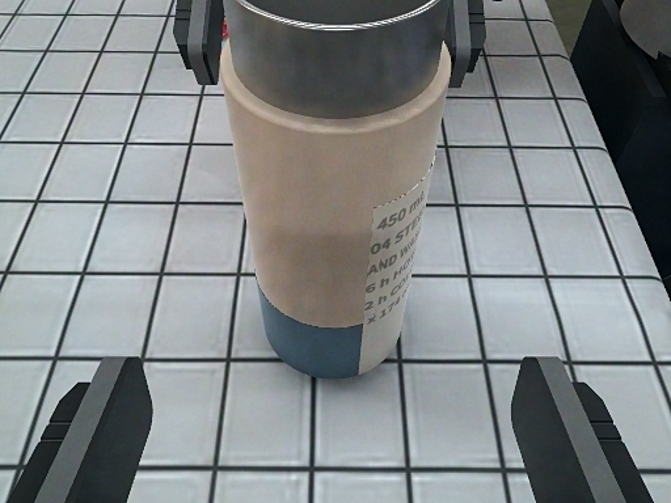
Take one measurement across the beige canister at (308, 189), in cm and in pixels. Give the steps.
True size ≈ 5.8 cm
Edges: (241, 189), (428, 189)
Size in the image = 428 - 241 = 187 px
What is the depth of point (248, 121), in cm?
14.9
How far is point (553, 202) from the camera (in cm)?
31.7
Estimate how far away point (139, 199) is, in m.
0.316
